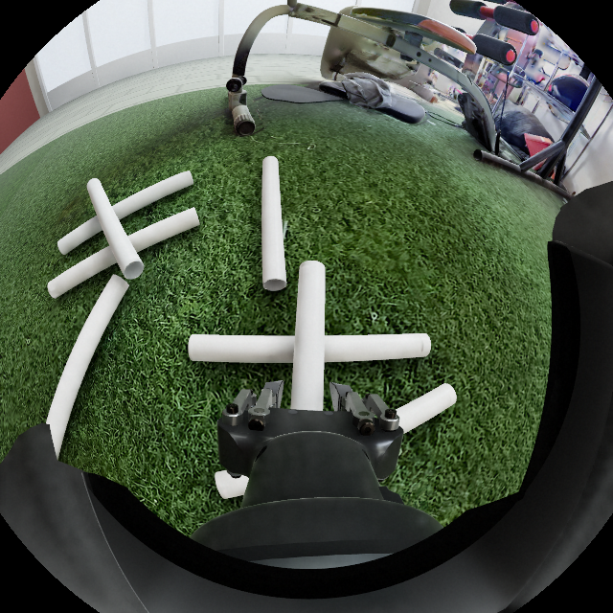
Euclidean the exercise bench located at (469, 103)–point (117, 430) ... 56.3 inches
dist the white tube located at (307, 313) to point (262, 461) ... 7.1 inches
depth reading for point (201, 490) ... 8.1 inches
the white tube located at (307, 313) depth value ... 9.8 inches
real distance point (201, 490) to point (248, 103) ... 39.1 inches
